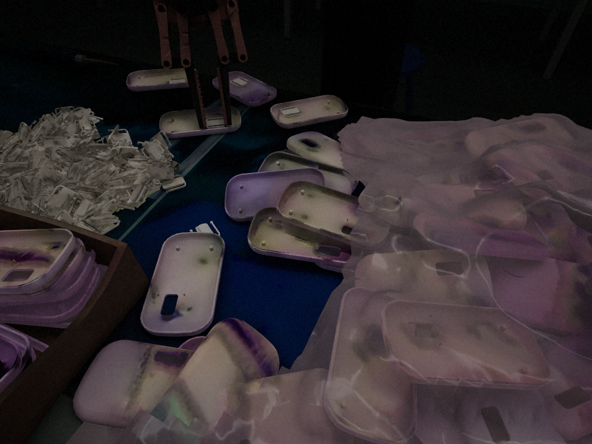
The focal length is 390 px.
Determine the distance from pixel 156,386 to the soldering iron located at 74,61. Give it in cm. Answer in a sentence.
The soldering iron located at 74,61 lies at a distance from pixel 156,386 of about 48.9 cm.
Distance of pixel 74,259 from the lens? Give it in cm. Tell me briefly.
From the lens, pixel 74,259 is about 22.8 cm away.
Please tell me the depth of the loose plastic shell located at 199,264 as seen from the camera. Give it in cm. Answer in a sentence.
Seen from the camera, the loose plastic shell located at 199,264 lies at a depth of 29.3 cm.
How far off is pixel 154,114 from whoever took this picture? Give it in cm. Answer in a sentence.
Relative to the camera, pixel 154,114 sits at a depth of 45.3 cm.
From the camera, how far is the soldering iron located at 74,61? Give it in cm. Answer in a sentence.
The soldering iron located at 74,61 sits 52.3 cm from the camera.
